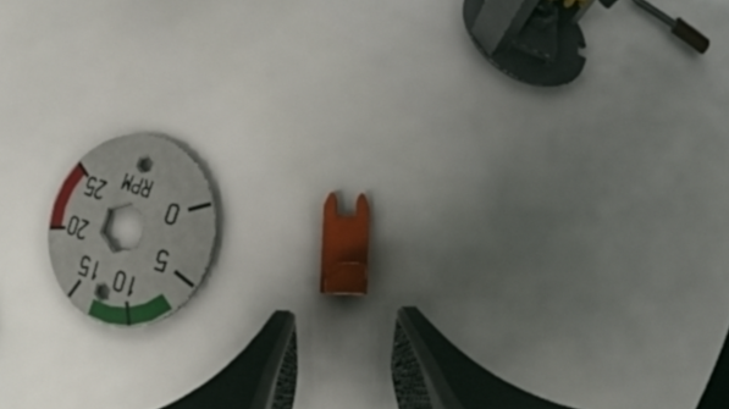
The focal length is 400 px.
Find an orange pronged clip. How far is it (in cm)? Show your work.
Pixel: (347, 242)
Edge pixels: (322, 242), (368, 244)
Size in pixels = sqrt((368 - 322)^2 + (244 - 242)^2) = 46 px
Real size: about 1.6 cm
Depth = focal length * real size / size in pixels = 400 * 1.6 / 46 = 13.9 cm
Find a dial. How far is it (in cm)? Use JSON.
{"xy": [184, 194], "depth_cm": 14.1}
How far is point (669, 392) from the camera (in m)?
0.123
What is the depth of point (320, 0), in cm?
16.9
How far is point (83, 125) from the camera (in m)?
0.153
